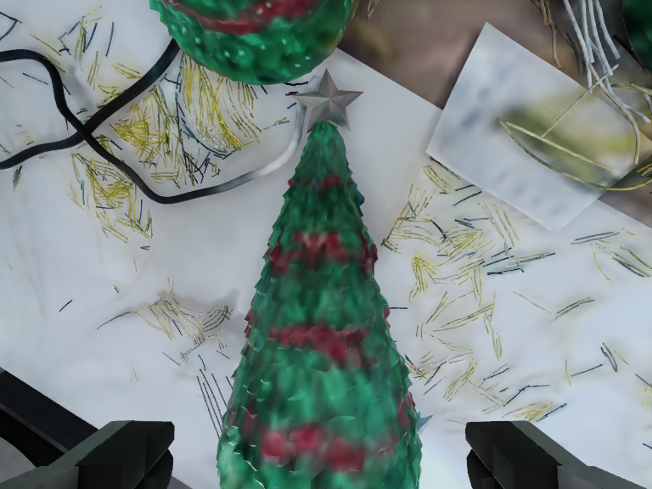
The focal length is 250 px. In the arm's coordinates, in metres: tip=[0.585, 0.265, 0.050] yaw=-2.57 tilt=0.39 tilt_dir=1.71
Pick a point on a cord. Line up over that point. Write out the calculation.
Cord: at (31, 152)
Spot straight below the gripper: (335, 363)
Offset right in the image ≈ -0.216 m
Offset up in the image ≈ 0.084 m
Image right, in the arm's axes = (cos(yaw), sin(yaw)) = (cos(-2.57), sin(-2.57)) = (-0.841, -0.541)
Image up, in the arm's axes = (-sin(yaw), cos(yaw)) = (0.541, -0.841)
Move = offset right × image right + offset up × image up = -0.216 × (-0.841, -0.541) + 0.084 × (0.541, -0.841) = (0.227, 0.046) m
Goal = tip + move = (0.585, 0.265) + (0.227, 0.046) = (0.812, 0.311) m
Length of the move = √(0.227² + 0.046²) = 0.232 m
Already lined up (within 0.02 m)? 0.232 ≥ 0.02, so no
